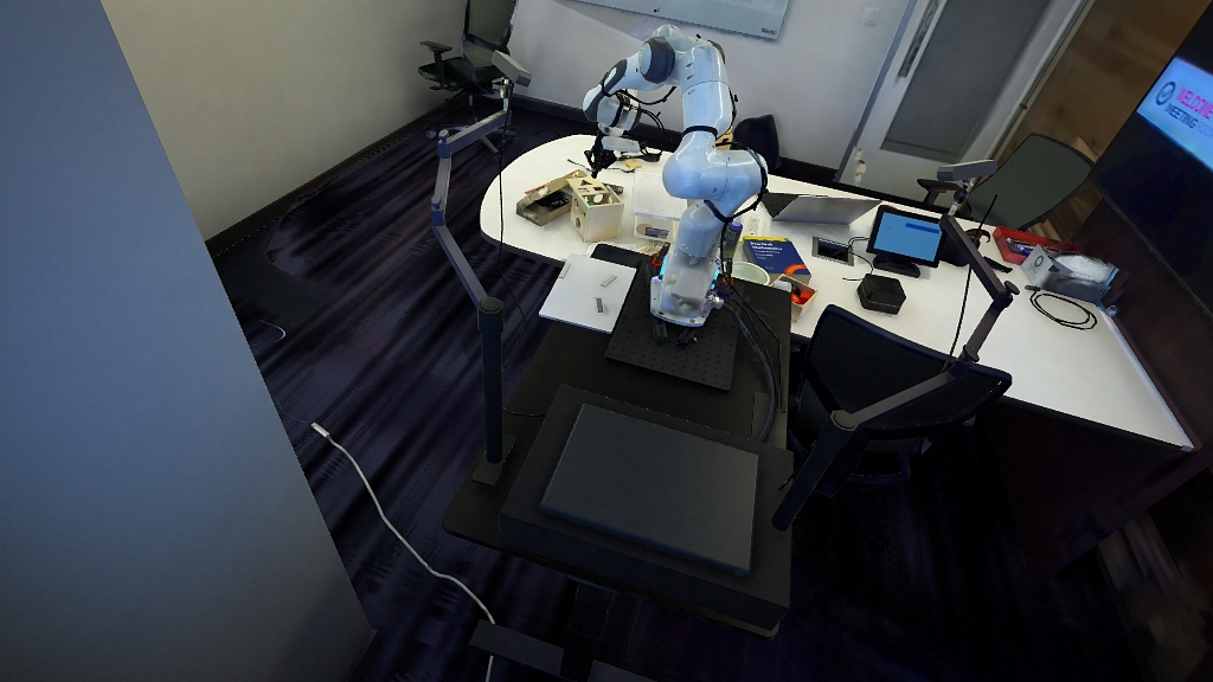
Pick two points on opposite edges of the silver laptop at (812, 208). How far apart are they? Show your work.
Physical size: about 39.7 cm
Edge pixels: (764, 206), (866, 212)
Apparent size = sqrt((866 - 764)^2 + (212 - 206)^2) = 102 px
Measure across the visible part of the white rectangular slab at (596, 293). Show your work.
Physical size: about 19.8 cm
Edge pixels: (554, 283), (624, 301)
Apparent size = sqrt((624 - 554)^2 + (301 - 283)^2) = 72 px
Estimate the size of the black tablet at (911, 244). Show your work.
Physical size: about 26.1 cm
Edge pixels: (870, 235), (942, 251)
Apparent size = sqrt((942 - 870)^2 + (251 - 235)^2) = 74 px
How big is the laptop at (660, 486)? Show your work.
Physical size: about 34.7 cm
Edge pixels: (561, 454), (754, 517)
Apparent size = sqrt((754 - 561)^2 + (517 - 454)^2) = 203 px
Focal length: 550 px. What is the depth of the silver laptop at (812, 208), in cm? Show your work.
Depth = focal length * physical size / apparent size = 550 * 39.7 / 102 = 214.1 cm
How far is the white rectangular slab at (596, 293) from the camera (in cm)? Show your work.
Depth = focal length * physical size / apparent size = 550 * 19.8 / 72 = 151.2 cm
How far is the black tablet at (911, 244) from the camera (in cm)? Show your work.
Depth = focal length * physical size / apparent size = 550 * 26.1 / 74 = 194.0 cm
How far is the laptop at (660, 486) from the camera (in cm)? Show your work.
Depth = focal length * physical size / apparent size = 550 * 34.7 / 203 = 94.0 cm
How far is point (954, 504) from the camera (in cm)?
224.4
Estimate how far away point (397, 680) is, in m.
1.562
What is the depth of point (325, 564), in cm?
121.6
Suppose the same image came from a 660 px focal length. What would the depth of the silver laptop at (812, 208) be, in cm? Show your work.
Depth = focal length * physical size / apparent size = 660 * 39.7 / 102 = 256.9 cm
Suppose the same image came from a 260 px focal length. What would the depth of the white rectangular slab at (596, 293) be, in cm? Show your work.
Depth = focal length * physical size / apparent size = 260 * 19.8 / 72 = 71.5 cm
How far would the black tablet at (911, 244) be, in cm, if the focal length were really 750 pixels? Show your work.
Depth = focal length * physical size / apparent size = 750 * 26.1 / 74 = 264.5 cm
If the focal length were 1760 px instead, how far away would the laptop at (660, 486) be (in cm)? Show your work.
Depth = focal length * physical size / apparent size = 1760 * 34.7 / 203 = 300.8 cm
